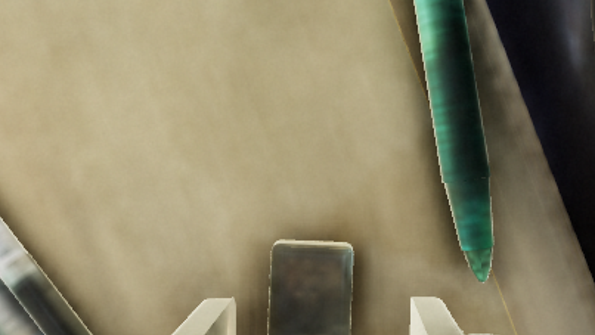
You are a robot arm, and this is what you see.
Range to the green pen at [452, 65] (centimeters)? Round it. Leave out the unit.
14
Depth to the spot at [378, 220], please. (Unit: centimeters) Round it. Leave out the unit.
15
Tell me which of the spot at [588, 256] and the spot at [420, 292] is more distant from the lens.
spot at [588, 256]
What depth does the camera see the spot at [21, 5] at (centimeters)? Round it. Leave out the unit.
16
